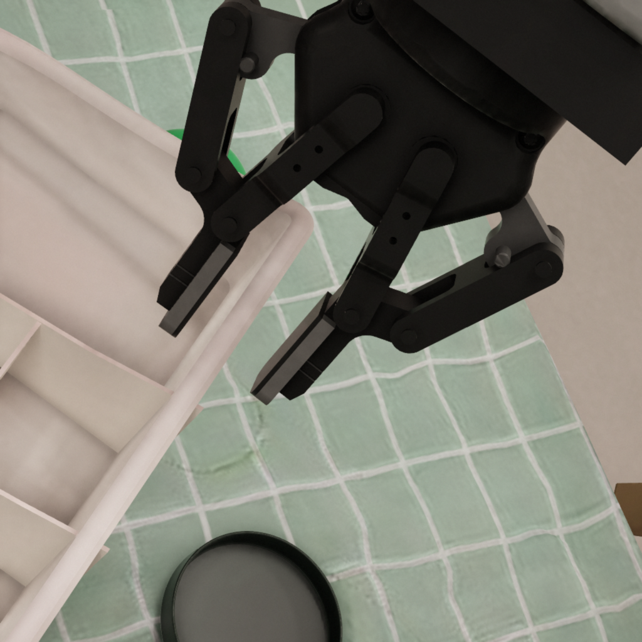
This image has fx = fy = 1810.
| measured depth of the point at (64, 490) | 59.0 centimeters. |
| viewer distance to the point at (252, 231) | 62.6 centimeters. |
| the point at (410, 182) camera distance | 54.0 centimeters. |
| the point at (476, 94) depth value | 51.0 centimeters. |
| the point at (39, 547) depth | 54.6 centimeters. |
